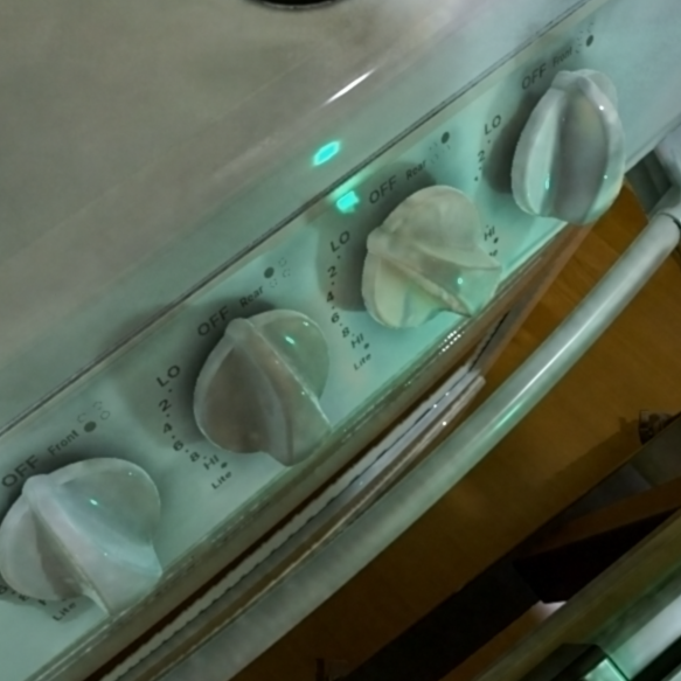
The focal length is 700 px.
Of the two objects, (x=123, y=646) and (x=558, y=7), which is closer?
(x=558, y=7)

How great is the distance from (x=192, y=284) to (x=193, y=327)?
1.4 cm

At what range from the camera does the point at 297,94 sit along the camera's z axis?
0.652ft

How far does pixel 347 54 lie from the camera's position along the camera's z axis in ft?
0.672

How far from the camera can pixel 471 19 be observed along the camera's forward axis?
219 millimetres

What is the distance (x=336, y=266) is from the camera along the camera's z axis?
0.770 feet

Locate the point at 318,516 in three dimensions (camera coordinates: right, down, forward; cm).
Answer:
(-2.1, 15.7, 61.1)

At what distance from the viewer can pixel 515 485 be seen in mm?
1099

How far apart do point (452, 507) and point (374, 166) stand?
0.925 meters

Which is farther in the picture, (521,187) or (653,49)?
(653,49)

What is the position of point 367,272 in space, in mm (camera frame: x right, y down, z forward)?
(8, -21, 229)

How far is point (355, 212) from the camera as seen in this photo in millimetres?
228

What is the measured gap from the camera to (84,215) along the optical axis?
178mm

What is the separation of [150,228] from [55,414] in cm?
5.8

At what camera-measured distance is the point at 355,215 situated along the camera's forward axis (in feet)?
0.750

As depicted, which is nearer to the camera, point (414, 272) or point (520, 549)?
point (414, 272)

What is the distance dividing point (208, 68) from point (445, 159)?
0.285ft

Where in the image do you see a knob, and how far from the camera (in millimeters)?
(275, 401), 204 millimeters
